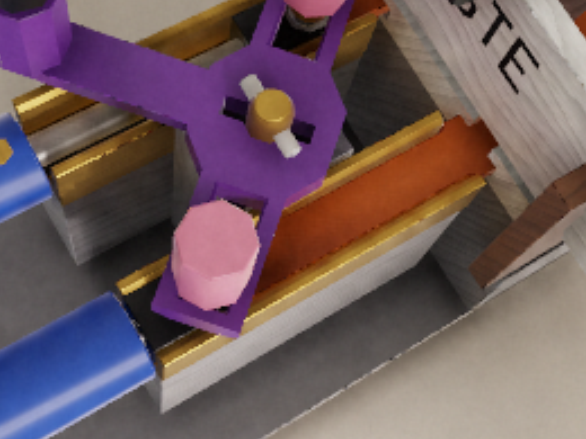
Find the depth of the point at [454, 347]. Give it in mm.
337 mm
does the point at [334, 19] exceed 200 mm in distance from the camera
(yes/no)
yes
How far is the point at [185, 356] away from the point at [456, 287]? Give it in mm.
112 mm
how far between the point at [400, 212] and the point at [334, 19]
Give it in mm.
47 mm
dist the point at [12, 397] to the point at [548, 203]? Give it in mm.
117 mm
How far away does the point at [456, 287] sit from the point where this was shot? Give it in mm.
330 mm
In this image, is the point at [548, 203] over 500 mm away from the camera? (yes/no)
no
